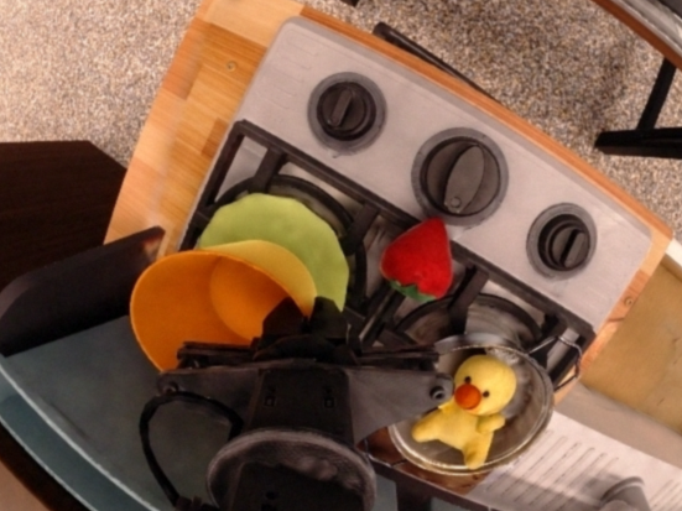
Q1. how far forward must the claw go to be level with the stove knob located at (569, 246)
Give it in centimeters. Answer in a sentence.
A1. The along-axis distance from the fingertips to the stove knob located at (569, 246) works out to 1.9 centimeters.

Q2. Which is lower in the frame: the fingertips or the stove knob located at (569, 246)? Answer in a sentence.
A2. The fingertips are lower in the frame.

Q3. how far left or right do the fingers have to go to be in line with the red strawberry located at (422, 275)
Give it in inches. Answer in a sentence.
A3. In the left-right direction, the red strawberry located at (422, 275) is displaced from the claw by 2.2 inches to the right.

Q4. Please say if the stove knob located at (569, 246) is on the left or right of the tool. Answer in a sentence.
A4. In this image, the stove knob located at (569, 246) sits on the gripper's right.

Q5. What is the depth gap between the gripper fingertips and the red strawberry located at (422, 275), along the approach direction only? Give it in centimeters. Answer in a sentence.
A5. The along-axis distance from the fingertips to the red strawberry located at (422, 275) works out to 1.1 centimeters.

